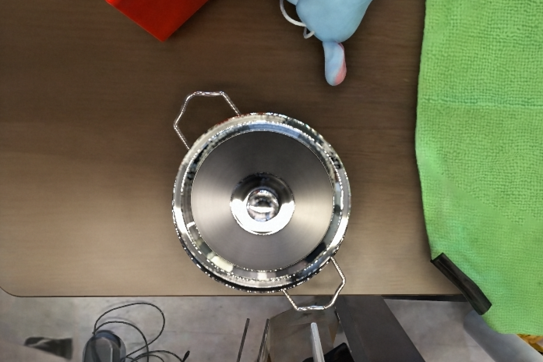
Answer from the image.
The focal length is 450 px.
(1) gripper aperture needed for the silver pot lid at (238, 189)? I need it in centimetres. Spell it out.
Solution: ten centimetres
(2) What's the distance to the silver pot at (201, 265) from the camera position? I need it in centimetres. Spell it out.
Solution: twenty-five centimetres
